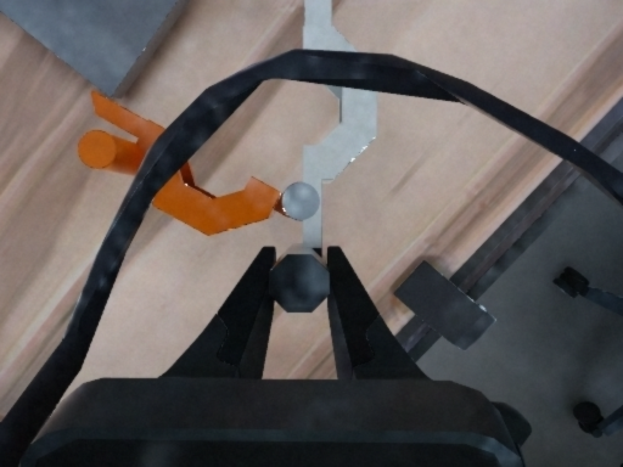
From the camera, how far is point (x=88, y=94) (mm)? About 212 mm.
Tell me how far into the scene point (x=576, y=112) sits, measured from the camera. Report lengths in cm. Somewhere near 21.7 cm.
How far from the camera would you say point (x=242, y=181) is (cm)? Around 22.2 cm.
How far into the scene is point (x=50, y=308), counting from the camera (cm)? The camera is 23.6 cm from point (x=50, y=308).
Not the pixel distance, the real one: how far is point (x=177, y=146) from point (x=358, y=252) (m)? Best guess: 0.164 m.
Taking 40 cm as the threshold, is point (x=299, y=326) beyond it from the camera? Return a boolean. false
